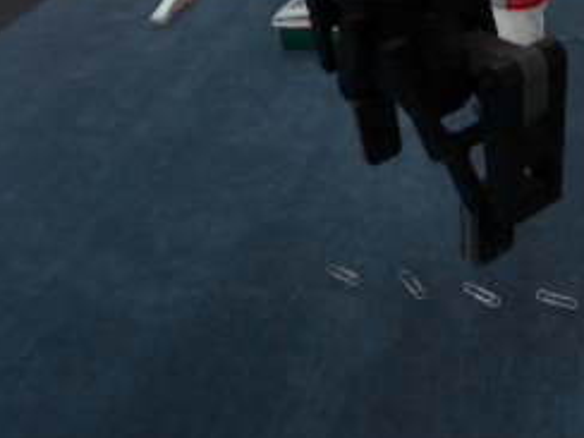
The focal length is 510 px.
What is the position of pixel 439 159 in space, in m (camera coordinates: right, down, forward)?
(0.059, -0.022, 0.184)

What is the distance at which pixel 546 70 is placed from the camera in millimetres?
137

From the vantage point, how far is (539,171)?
16.4 centimetres

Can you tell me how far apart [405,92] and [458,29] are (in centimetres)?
3.2

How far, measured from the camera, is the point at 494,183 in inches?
6.32

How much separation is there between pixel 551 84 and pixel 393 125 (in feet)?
0.441

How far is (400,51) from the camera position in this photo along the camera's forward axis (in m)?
0.177

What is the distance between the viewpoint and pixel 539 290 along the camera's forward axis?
0.994 feet

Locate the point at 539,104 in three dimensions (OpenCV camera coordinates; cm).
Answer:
(7.7, -3.5, 14.1)

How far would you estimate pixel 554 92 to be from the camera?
141 millimetres

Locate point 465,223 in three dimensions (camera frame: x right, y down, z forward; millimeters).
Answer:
(76, 2, 198)

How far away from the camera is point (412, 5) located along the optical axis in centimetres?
16.5

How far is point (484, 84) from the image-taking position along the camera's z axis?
14.0 centimetres

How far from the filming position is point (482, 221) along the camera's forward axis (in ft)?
0.628
